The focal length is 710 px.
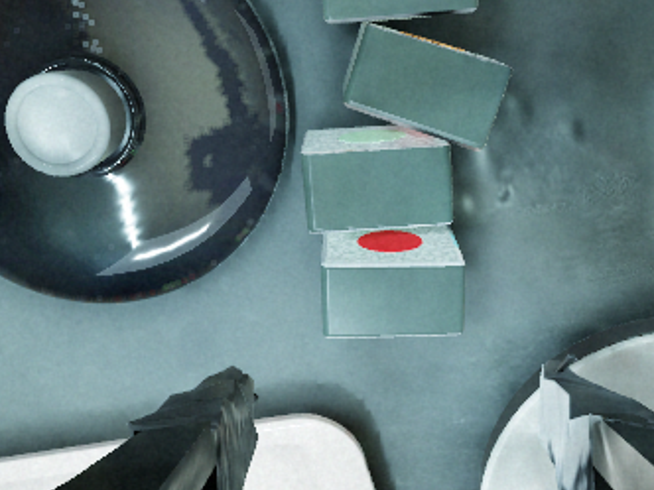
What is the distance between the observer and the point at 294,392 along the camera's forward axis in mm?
237

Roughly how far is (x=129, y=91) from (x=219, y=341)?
85 millimetres

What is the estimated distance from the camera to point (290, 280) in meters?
0.225

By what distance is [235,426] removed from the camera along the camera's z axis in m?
0.132

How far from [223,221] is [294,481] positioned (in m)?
0.095

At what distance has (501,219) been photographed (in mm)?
216

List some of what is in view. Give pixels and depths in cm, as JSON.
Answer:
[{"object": "dark green block", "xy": [341, 170], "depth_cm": 17.6}, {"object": "pot lid", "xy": [65, 132], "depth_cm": 18.0}]

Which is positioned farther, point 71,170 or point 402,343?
point 402,343

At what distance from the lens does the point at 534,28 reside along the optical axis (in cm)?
19.8

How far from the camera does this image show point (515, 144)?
208 mm

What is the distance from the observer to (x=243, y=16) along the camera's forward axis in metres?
0.191

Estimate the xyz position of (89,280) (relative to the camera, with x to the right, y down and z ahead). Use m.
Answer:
(-0.069, 0.010, 0.214)

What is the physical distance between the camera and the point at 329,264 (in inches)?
7.26

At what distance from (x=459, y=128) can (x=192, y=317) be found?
0.354 ft

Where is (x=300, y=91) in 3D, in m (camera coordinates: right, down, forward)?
(-0.007, -0.045, 0.207)

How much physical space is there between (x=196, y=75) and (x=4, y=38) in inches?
2.00

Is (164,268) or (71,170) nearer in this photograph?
(71,170)
